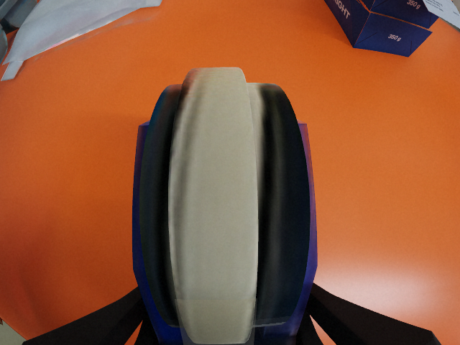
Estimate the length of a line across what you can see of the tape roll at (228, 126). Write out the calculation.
Physical span ~ 2.7 cm
Edges: (139, 197), (309, 197)
Span in pixels = 309 - 139 = 170 px
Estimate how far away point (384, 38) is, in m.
0.194
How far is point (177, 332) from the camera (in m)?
0.071
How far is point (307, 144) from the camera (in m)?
0.070
